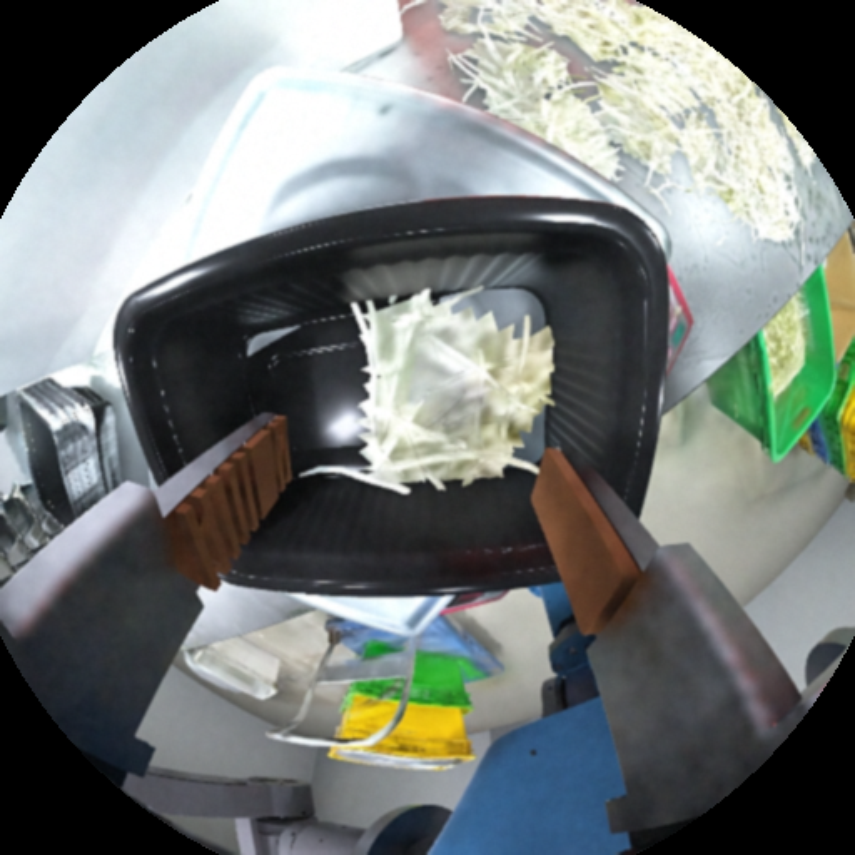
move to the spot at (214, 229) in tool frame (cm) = left: 9.5, then up: 7.6, then forward: 6.7
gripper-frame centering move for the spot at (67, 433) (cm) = left: 33.5, then down: 3.6
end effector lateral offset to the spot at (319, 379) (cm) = left: 4.6
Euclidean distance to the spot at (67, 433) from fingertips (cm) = 34.7
